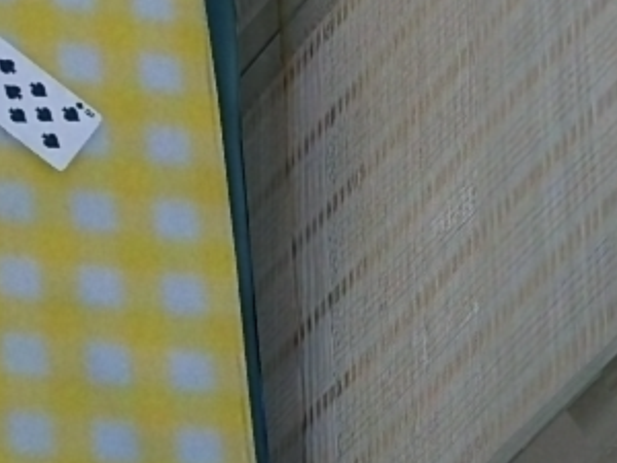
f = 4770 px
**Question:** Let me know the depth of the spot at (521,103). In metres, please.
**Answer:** 2.88 metres

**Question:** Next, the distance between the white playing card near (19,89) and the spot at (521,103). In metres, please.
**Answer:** 0.36 metres

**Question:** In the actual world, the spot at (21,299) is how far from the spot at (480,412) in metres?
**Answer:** 0.32 metres

